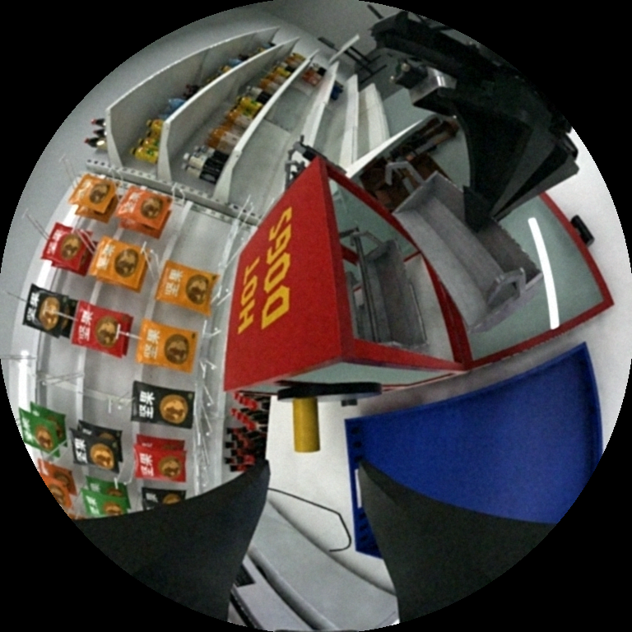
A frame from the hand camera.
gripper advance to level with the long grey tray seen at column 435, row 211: 0.065 metres
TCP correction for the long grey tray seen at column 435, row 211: right 0.091 metres and up 0.141 metres
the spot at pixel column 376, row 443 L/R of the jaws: right
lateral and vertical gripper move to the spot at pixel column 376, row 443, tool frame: right 0.079 metres and down 0.108 metres
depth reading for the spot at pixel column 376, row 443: 0.245 metres
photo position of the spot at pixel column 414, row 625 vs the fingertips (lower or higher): lower
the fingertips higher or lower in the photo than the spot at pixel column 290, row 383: lower
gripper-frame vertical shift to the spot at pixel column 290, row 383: up 0.021 metres
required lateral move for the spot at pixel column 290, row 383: left
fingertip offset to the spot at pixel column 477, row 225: right 0.099 metres, up 0.119 metres and forward 0.028 metres
